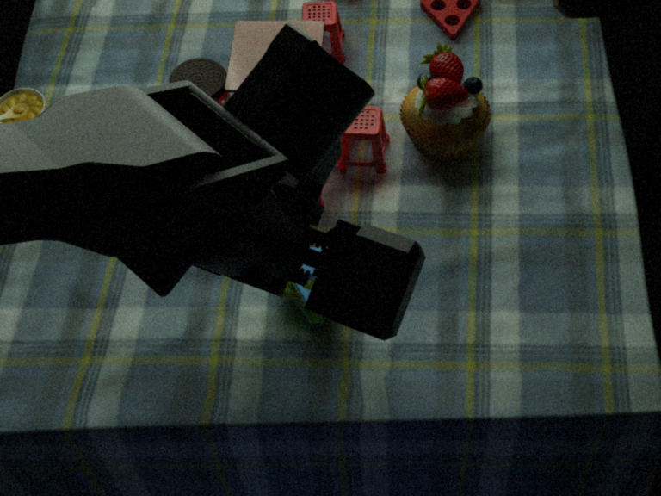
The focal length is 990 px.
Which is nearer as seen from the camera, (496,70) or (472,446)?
(472,446)

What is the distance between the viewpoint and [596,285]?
706mm

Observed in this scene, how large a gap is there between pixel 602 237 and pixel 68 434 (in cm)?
40.3

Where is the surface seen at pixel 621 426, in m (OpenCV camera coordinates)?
(0.195, 0.119, 0.665)

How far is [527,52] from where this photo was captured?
0.836 meters

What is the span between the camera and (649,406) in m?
0.653

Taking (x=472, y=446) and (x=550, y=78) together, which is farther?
(x=550, y=78)

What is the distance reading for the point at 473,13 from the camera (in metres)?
0.862

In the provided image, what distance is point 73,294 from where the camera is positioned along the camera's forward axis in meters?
0.730

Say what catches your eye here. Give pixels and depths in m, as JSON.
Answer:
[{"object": "red stool", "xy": [354, 131], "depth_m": 0.746}, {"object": "strawberry cupcake", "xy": [431, 116], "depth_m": 0.742}, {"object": "red triangle", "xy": [457, 16], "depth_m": 0.853}]

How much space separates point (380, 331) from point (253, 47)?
0.283 m

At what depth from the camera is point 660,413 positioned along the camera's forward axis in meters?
0.651

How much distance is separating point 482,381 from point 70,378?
0.284 m

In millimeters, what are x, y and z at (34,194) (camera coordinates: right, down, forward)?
(-115, -21, 388)

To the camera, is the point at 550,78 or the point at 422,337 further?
the point at 550,78

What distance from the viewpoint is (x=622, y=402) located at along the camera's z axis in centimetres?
65.6

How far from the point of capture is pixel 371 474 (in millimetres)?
730

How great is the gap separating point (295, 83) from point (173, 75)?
31.3 cm
